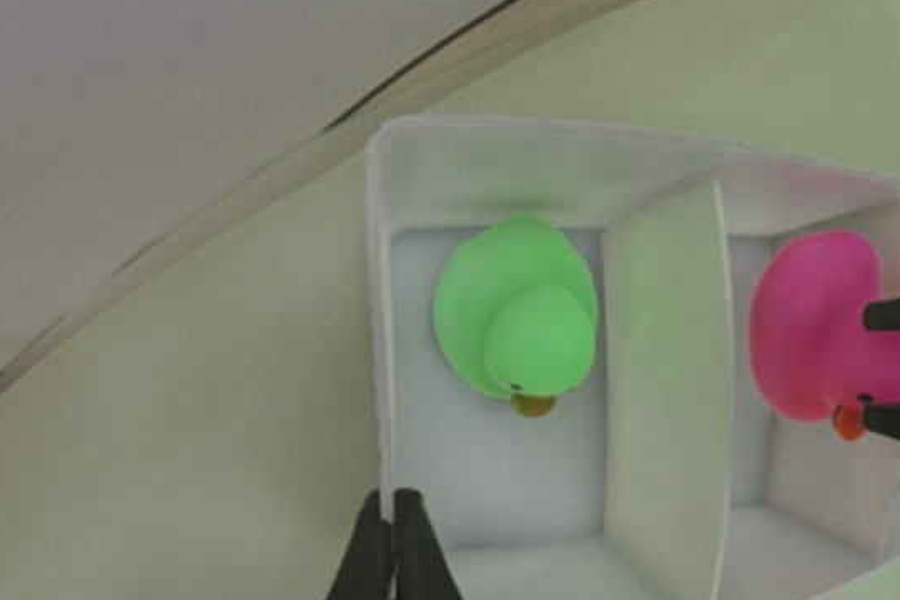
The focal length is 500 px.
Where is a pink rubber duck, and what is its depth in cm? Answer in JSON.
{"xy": [796, 369], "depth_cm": 9.6}
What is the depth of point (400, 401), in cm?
15.8
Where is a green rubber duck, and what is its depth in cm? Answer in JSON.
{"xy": [496, 288], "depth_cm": 13.2}
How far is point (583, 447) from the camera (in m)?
0.16
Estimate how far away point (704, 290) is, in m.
0.10
